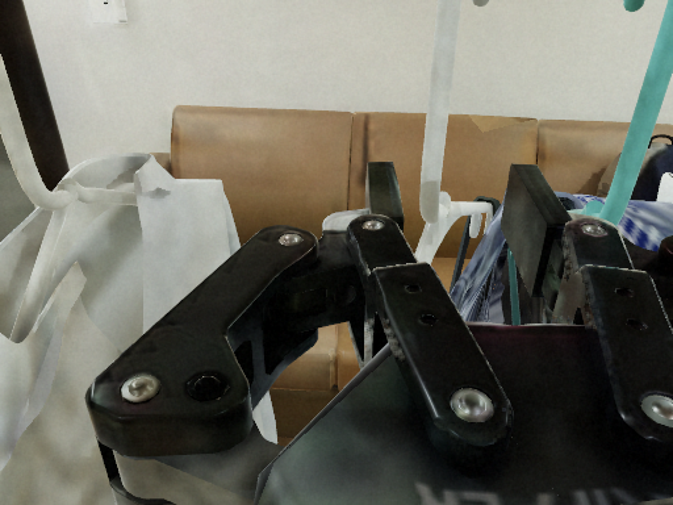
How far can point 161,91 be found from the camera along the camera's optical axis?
1.97m

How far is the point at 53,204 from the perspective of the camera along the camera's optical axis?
204 millimetres

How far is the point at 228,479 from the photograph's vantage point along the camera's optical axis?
0.08 metres

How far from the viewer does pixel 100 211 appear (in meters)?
0.24

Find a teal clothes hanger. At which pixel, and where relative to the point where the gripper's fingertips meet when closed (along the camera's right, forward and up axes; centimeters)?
[643,126], offset (5.7, -0.2, 1.9)

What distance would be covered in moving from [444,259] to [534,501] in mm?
1840

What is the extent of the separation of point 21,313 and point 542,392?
17.5 cm

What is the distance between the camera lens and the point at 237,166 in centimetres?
184.0

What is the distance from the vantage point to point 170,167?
1.86m

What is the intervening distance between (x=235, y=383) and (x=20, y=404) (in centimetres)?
12.1

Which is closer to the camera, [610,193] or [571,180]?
[610,193]

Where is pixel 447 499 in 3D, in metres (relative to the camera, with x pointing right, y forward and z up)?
(0.014, 0.071, -0.031)

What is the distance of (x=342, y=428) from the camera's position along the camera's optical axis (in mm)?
81

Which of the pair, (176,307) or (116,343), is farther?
(116,343)

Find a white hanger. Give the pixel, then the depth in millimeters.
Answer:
(447, 28), 159 millimeters

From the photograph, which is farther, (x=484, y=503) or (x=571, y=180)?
(x=571, y=180)

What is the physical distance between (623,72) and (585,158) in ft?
1.05

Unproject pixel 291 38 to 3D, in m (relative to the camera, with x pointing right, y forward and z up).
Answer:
(-0.147, 1.849, 0.691)

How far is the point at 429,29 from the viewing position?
1.81 meters
